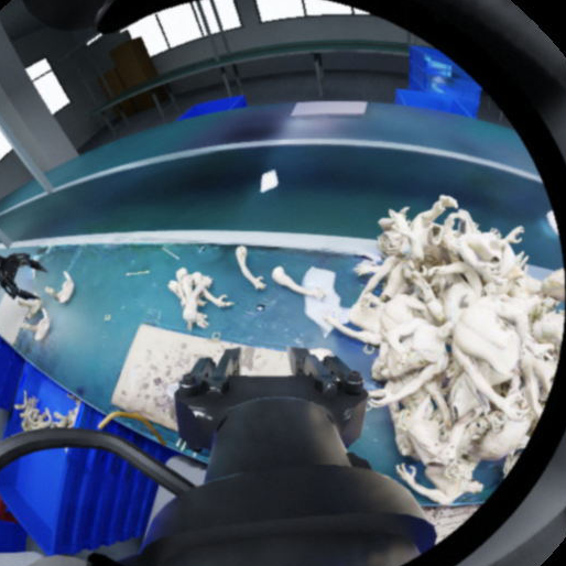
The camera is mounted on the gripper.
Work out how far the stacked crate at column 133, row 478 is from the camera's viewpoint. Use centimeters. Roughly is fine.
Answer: 60
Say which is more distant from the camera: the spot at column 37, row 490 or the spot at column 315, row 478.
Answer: spot at column 37, row 490
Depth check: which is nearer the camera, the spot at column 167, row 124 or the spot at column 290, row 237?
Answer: spot at column 290, row 237
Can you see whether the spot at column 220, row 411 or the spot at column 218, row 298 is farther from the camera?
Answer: spot at column 218, row 298
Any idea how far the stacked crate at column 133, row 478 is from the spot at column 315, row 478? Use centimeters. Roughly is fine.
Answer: 94
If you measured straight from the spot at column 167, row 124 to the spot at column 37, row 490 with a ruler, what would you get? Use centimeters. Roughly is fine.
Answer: 164
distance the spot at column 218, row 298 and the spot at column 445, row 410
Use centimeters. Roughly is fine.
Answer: 38
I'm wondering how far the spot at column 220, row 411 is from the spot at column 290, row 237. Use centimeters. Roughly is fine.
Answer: 44
